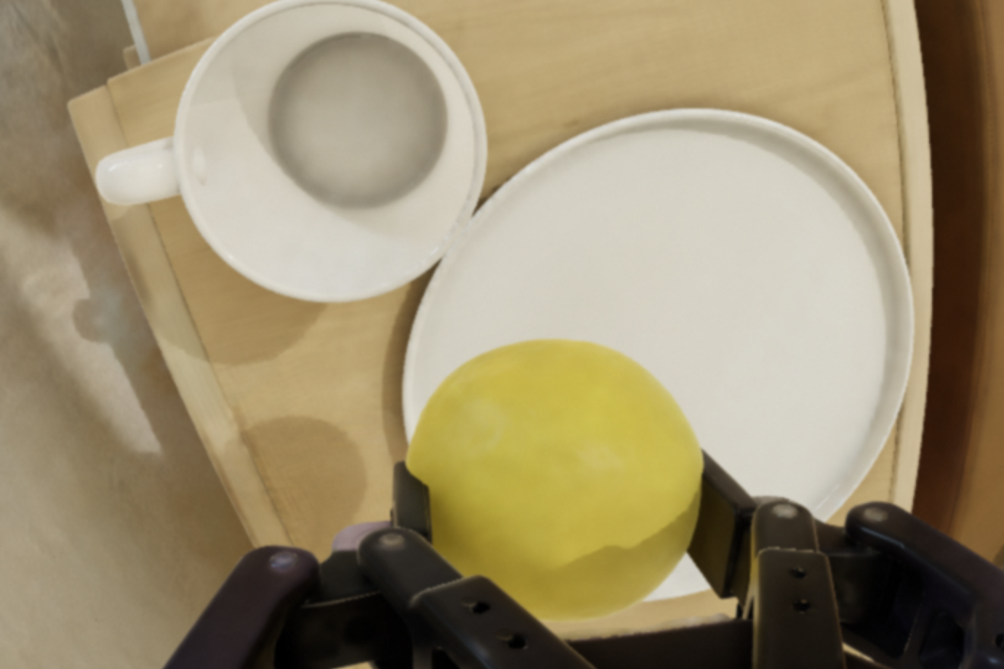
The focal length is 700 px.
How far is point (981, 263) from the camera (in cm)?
35.1
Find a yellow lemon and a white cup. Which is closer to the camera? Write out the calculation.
Yellow lemon: at (505, 451), depth ≈ 13.4 cm
White cup: at (386, 129), depth ≈ 28.2 cm
Comparison: 13.4 < 28.2
Answer: yellow lemon
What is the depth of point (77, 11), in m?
0.473
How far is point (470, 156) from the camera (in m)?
0.208
